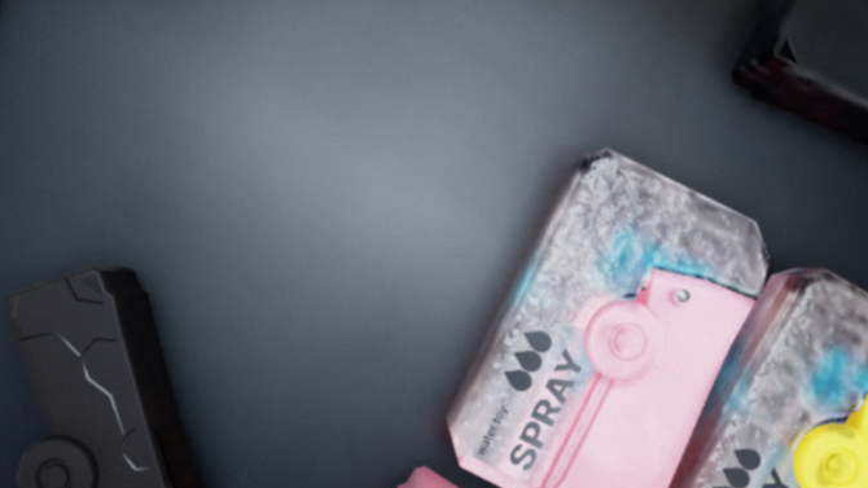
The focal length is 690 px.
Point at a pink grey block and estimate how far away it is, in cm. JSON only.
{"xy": [623, 413], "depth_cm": 17.5}
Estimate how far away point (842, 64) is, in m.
0.17
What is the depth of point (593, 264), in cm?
17.6
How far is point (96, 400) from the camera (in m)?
0.18
